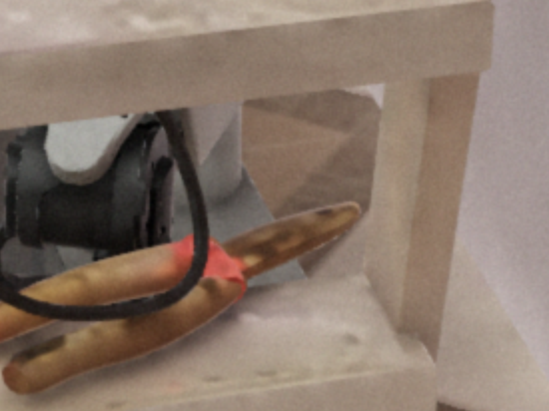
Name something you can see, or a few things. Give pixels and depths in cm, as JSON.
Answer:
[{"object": "black cable", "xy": [80, 314], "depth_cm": 131.2}, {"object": "pliers", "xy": [100, 348], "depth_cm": 137.4}]

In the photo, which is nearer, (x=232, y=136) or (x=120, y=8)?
(x=120, y=8)

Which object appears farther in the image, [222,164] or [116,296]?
[222,164]

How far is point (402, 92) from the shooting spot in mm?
1328

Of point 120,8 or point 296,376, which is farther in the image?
point 296,376

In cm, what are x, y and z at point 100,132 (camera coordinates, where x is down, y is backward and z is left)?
(-3.2, -145.4, 7.7)

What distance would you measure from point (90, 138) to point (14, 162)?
48 mm

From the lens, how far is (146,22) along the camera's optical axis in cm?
118.8

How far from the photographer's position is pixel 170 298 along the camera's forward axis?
1.33 metres

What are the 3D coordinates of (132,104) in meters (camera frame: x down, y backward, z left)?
(-0.037, -1.187, 0.052)

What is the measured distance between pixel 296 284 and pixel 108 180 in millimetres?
97

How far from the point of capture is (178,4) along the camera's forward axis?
47.25 inches

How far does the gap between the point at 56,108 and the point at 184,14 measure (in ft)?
0.19

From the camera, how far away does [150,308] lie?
1328 millimetres

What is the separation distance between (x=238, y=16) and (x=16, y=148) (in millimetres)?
317

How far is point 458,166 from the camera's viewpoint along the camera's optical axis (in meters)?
1.33

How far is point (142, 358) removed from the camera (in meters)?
1.40

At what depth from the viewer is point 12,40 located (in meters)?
1.18
